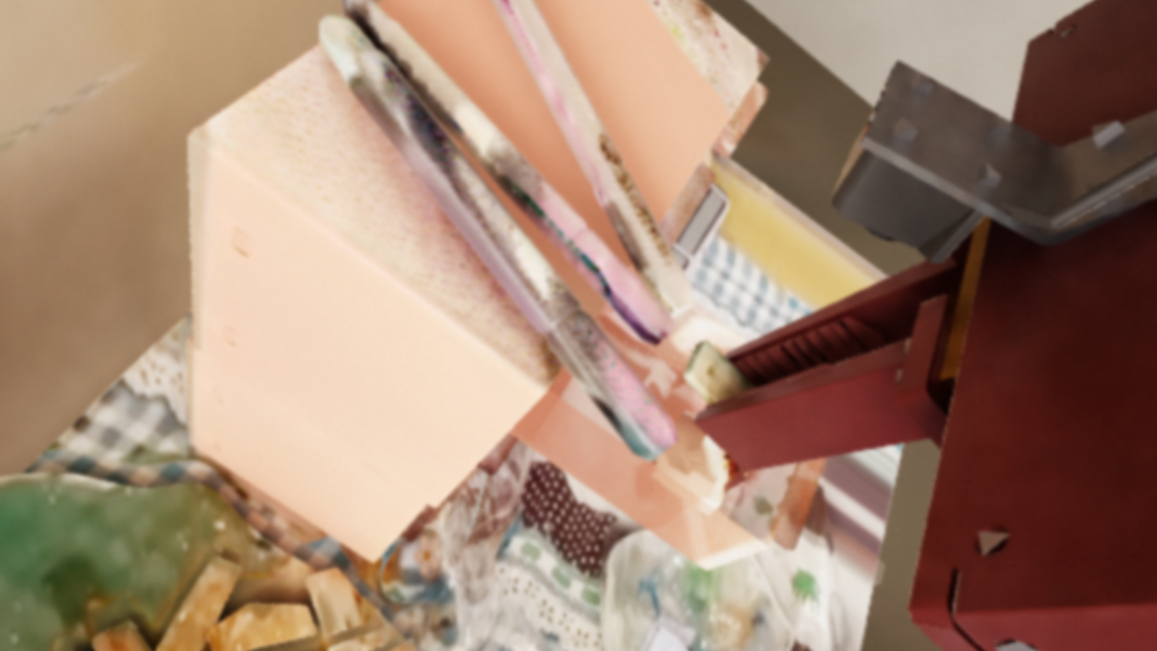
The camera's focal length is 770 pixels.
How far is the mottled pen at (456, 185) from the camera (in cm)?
19.2
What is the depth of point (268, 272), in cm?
20.6
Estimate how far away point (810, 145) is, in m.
1.918
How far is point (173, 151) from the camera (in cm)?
62.3
